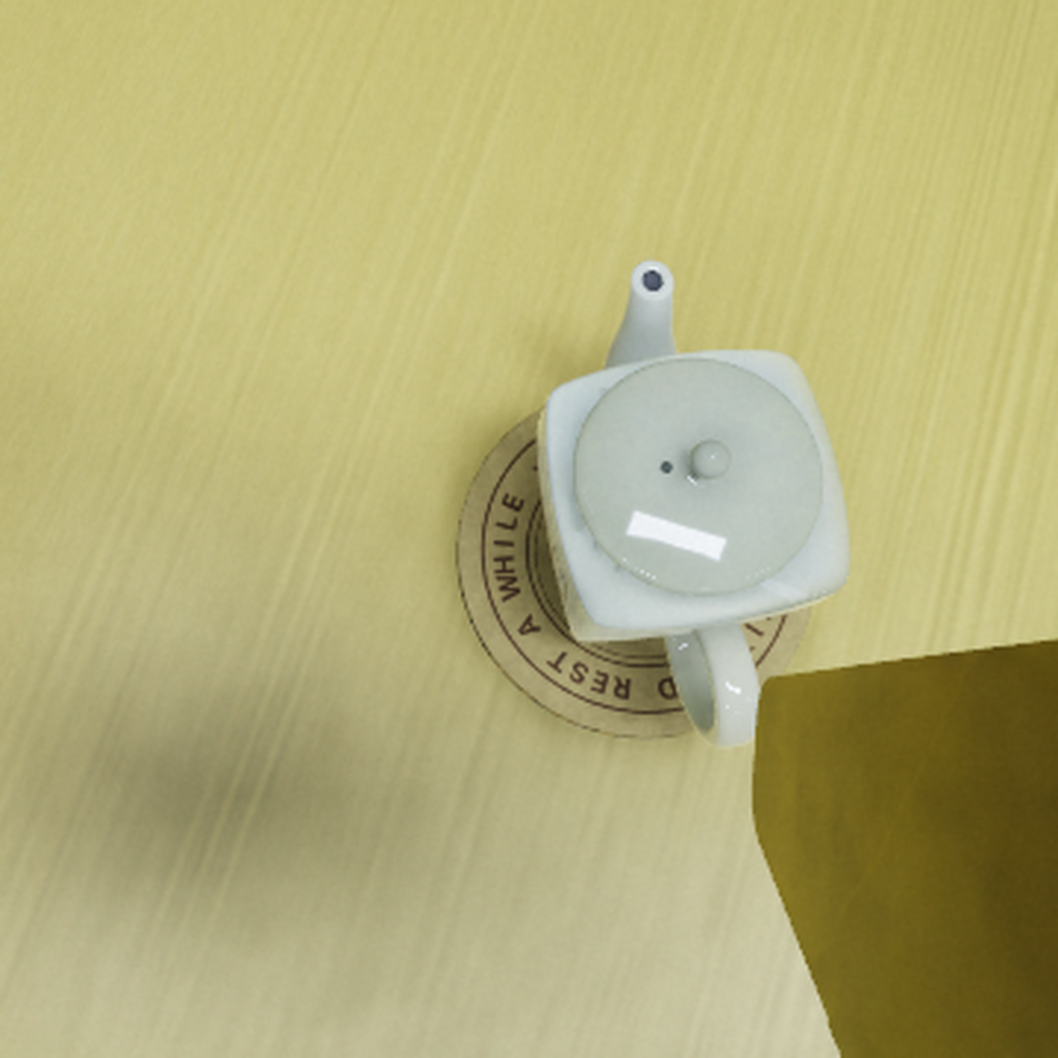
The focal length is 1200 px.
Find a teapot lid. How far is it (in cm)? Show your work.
Position in the image: (680, 459)
Edges: (573, 477), (822, 477)
Apparent span = 822 - 573 = 249 px
Physical span ≈ 5.2 cm
Distance = focal length · physical span / apparent span = 1200 · 5.2 / 249 = 25.1 cm
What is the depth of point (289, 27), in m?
0.367
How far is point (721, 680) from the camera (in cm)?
25.2
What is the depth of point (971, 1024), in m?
0.073
